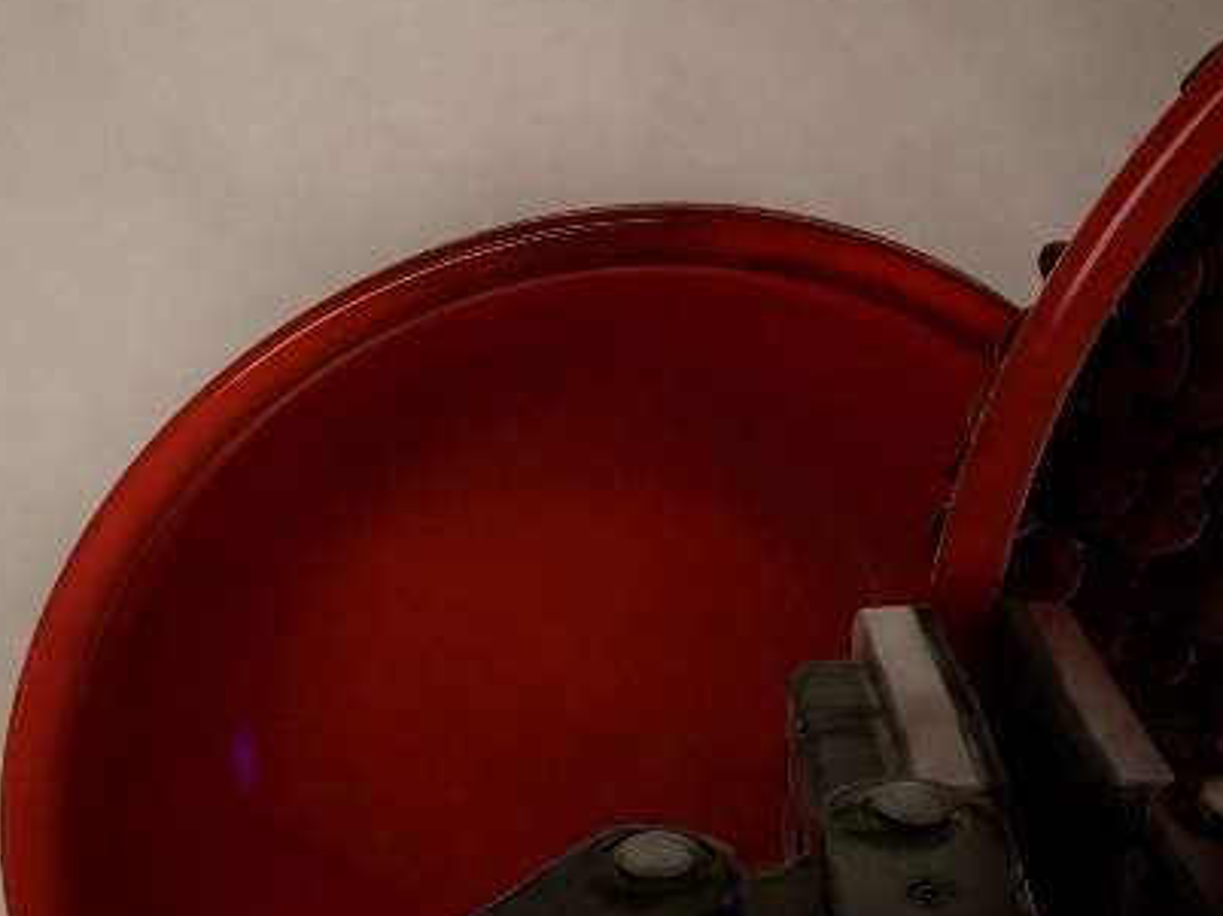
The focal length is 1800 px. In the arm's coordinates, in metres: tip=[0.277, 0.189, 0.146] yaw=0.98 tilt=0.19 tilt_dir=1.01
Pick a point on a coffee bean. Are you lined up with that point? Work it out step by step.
Coffee bean: at (1163, 479)
Going straight down, the gripper lands at: (678, 385)
Offset right in the image ≈ 0.032 m
Offset up in the image ≈ 0.012 m, after correcting for the viewing angle (in raw pixels, the point is below the landing spot)
Image right, in the arm's axes = (cos(yaw), sin(yaw)) = (cos(0.98), sin(0.98)) = (0.557, 0.830)
Image up, in the arm's axes = (-sin(yaw), cos(yaw)) = (-0.830, 0.557)
Move = offset right * image right + offset up * image up = 0.032 * (0.557, 0.830) + 0.012 * (-0.830, 0.557) = (0.008, 0.033) m
Goal = tip + move = (0.277, 0.189) + (0.008, 0.033) = (0.285, 0.222) m
Length of the move = sqrt(0.008^2 + 0.033^2) = 0.034 m
Lined up (within 0.02 m)? 0.034 >= 0.02, so no
